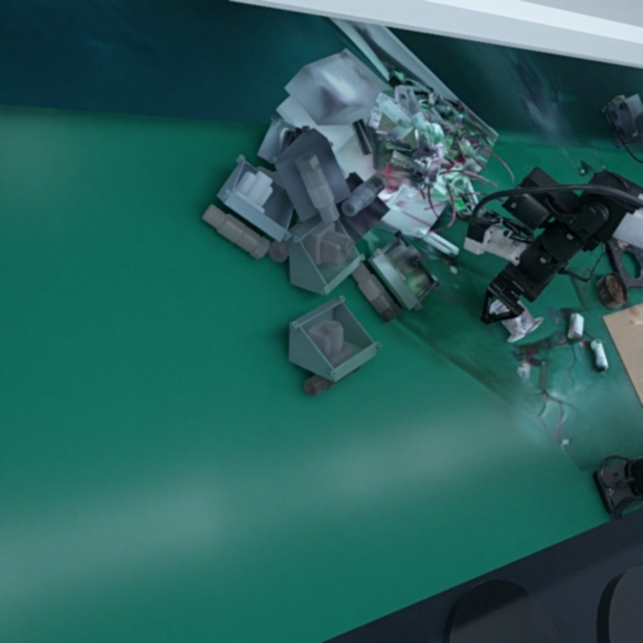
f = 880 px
In this image, the depth of the point at column 331, row 212 is roughly 1.107m.
Of the loose housing seen at column 326, row 354 and the point at column 432, row 166, the one farther from the camera is the point at column 432, row 166.
The estimated depth of the point at column 592, row 189 from the camera is 1.118m.
Straight-line distance, the point at column 563, row 216 to the loose housing seen at column 326, row 354: 0.378m.
The 3D distance between the point at column 592, row 189 and the point at column 624, row 216 comes to 0.065m.
In this image, the depth of the point at column 358, row 222 is roughly 1.194m.
The camera is separated from the point at column 331, row 280 by 1.136m.
